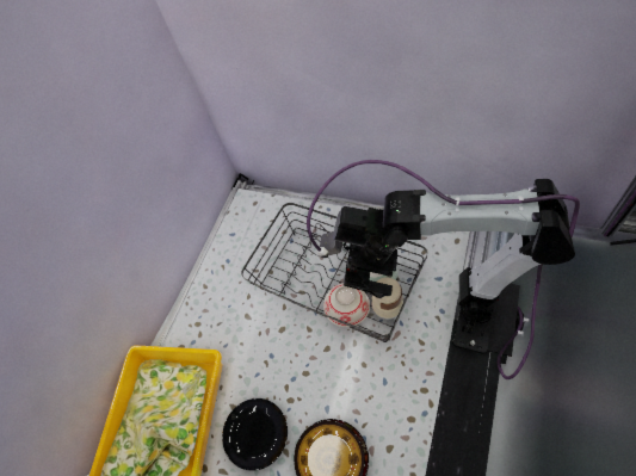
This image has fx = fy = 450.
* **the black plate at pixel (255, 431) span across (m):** 0.15
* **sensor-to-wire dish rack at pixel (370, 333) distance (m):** 1.00
